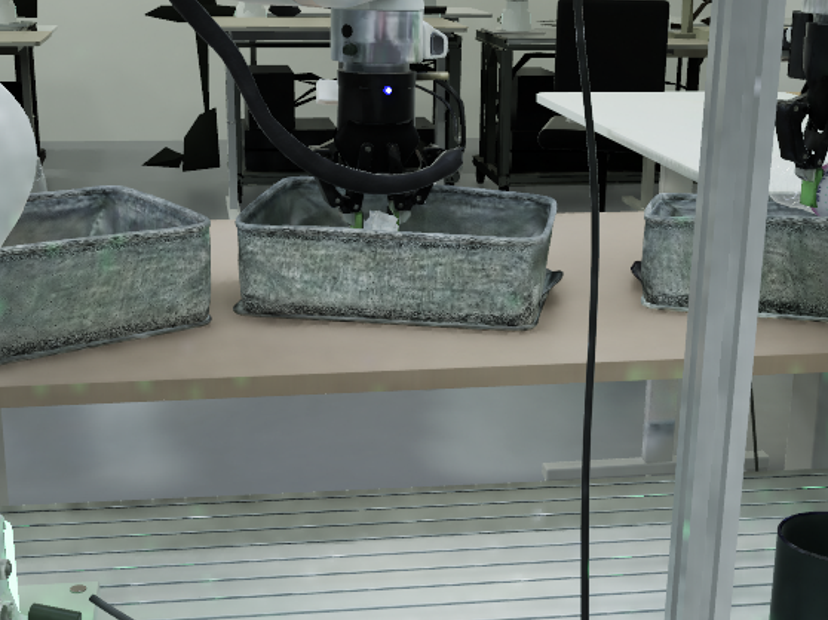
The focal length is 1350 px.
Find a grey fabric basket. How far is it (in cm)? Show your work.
Pixel: (307, 251)
Opposite edges: (237, 244), (547, 262)
Span in pixels = √((547 − 237)² + (262 − 244)²) = 311 px
Real span ≈ 27.6 cm
Distance from the camera = focal length × real span / span in pixels = 1350 × 27.6 / 311 = 119.8 cm
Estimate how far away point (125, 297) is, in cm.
113.3
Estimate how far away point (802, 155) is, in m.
1.27
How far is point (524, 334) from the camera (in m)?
1.19
